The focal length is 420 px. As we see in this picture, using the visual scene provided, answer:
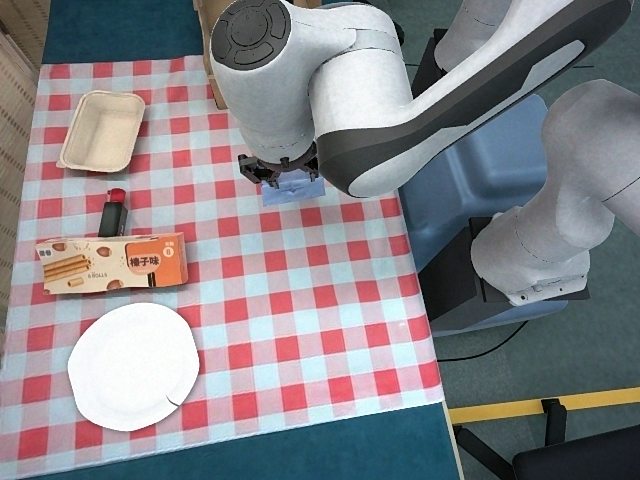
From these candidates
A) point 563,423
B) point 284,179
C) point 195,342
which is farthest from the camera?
point 563,423

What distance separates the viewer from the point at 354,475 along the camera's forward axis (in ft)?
2.174

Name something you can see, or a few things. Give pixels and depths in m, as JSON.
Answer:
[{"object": "white round paper disc", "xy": [122, 386], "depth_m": 0.685}, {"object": "black bottle", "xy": [110, 227], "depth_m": 0.745}, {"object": "beige food tray", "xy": [111, 121], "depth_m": 0.866}]

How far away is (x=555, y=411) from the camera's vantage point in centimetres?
135.0

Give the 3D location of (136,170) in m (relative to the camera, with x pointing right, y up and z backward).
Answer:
(-0.364, 0.138, -0.830)

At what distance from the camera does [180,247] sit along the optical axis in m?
0.714

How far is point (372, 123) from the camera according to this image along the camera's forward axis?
0.345 metres

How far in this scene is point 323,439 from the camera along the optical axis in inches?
26.70

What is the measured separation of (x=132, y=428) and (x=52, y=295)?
27.5 cm

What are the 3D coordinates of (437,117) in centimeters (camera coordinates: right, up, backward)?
(8.9, 9.3, -31.7)

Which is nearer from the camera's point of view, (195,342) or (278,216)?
(195,342)

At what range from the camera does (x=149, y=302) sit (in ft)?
2.422

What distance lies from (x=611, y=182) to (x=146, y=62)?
909 millimetres

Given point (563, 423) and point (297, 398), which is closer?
point (297, 398)

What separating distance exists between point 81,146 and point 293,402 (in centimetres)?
63.4

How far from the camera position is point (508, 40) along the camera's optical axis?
0.281 meters

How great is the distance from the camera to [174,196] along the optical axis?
2.675 ft

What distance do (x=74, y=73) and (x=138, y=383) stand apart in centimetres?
67.5
